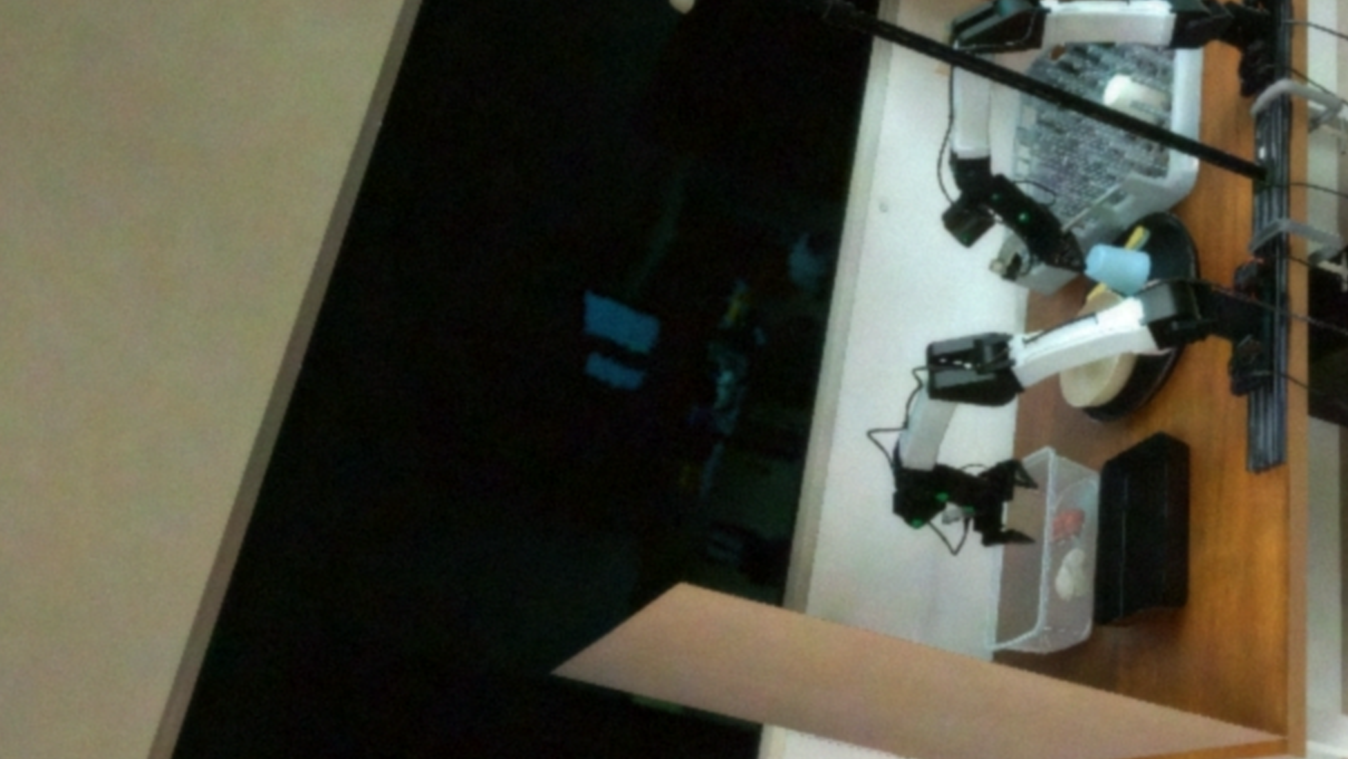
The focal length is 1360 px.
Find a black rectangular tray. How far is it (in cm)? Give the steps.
Location: (1132, 519)
Endpoints: (1141, 439), (1141, 622)
Apparent size = 622 - 439 = 183 px
Physical size ~ 27.6 cm
Distance = focal length * physical size / apparent size = 1360 * 27.6 / 183 = 205.1 cm
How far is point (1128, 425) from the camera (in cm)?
220.5
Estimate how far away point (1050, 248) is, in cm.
220.5
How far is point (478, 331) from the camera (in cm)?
241.1
